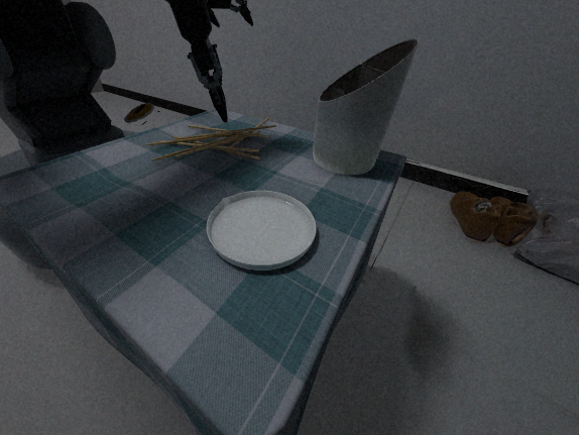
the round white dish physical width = 0.12 metres
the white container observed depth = 0.33 metres
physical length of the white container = 0.19 metres
